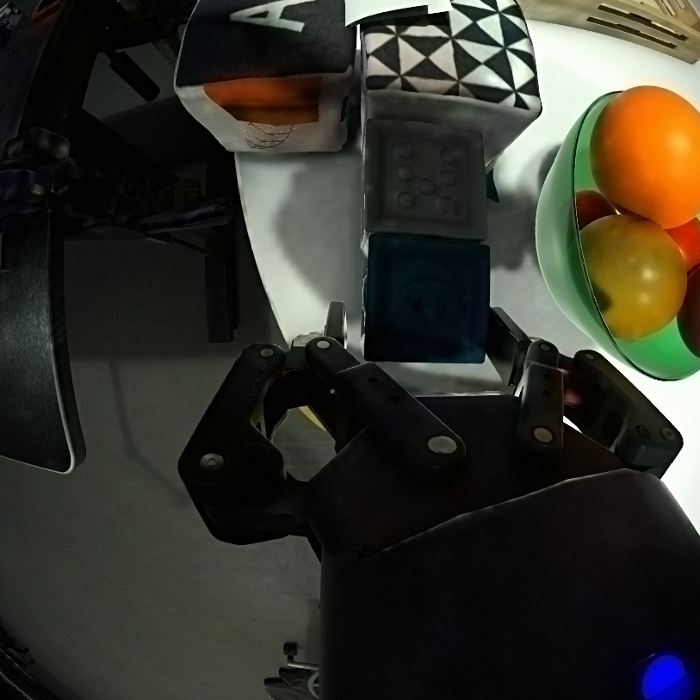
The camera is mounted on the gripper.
The camera sees the orange fruit @ (652, 134) at a depth of 0.080 metres.
Depth comparison of the black block @ (300, 74) and the blue cube @ (429, 306): the farther is the blue cube.
In camera coordinates, point (22, 179) has a depth of 0.110 metres.
